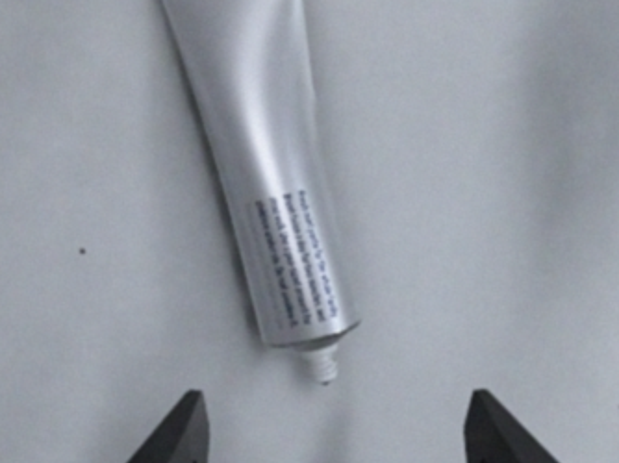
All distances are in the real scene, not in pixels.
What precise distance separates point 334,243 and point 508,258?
8.4 centimetres

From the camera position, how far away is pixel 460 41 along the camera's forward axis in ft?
0.70

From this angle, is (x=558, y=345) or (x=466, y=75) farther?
(x=558, y=345)

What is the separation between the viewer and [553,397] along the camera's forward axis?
24.2cm

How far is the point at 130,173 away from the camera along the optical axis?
19.8cm

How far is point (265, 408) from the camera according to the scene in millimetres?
218

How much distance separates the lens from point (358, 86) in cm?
20.8

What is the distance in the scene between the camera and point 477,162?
8.68 inches

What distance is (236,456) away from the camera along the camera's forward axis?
218 mm

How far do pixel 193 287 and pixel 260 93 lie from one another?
0.07 m

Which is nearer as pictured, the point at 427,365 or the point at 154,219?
the point at 154,219

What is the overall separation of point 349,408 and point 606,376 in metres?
0.12

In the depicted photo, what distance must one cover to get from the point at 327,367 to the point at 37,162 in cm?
12.1

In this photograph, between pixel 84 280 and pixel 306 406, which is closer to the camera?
pixel 84 280

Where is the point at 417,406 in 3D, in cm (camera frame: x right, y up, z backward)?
(4.3, -7.1, -23.0)

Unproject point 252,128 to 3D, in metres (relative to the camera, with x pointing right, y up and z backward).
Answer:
(-0.017, 0.031, -0.179)

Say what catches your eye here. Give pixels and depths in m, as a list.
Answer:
- silver toothpaste tube [228, 13]: 0.185 m

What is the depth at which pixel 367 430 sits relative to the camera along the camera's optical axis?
0.744 ft
